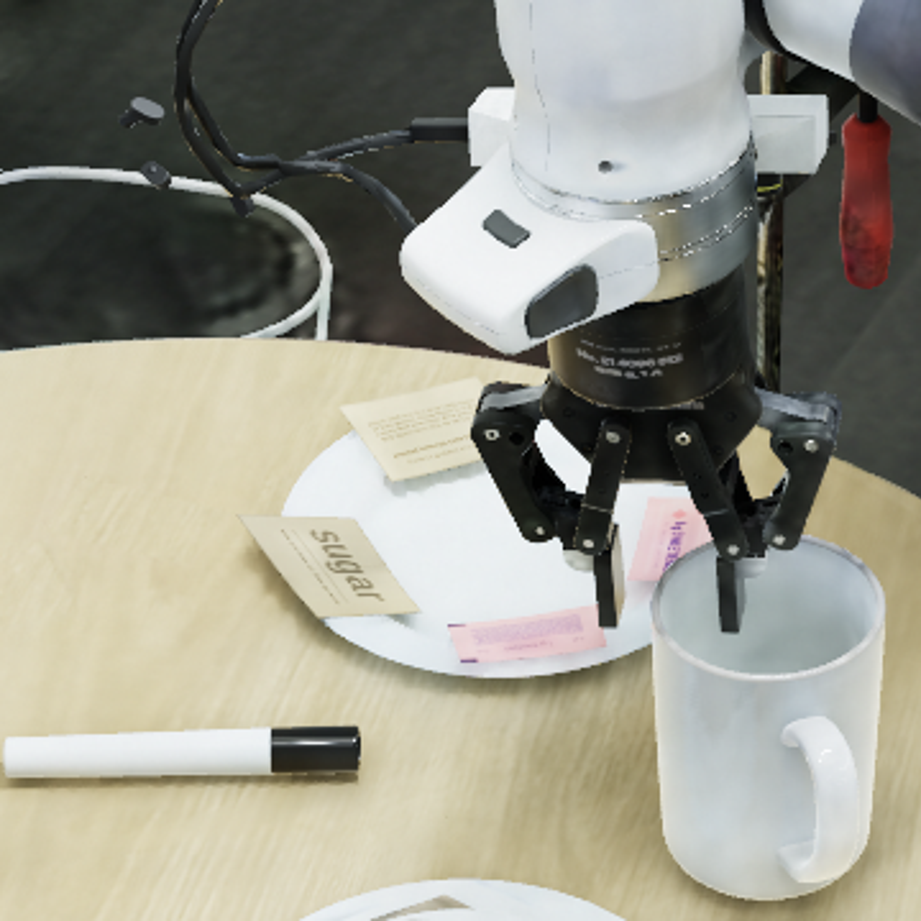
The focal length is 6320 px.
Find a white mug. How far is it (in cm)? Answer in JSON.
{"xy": [802, 707], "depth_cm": 237.3}
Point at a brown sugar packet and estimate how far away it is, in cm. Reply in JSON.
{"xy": [336, 579], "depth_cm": 257.9}
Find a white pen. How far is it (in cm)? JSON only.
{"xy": [116, 753], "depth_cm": 249.0}
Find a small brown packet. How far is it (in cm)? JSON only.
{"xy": [410, 425], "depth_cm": 265.7}
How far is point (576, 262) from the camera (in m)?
2.246
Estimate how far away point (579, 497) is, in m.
2.394
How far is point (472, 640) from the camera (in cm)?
254.9
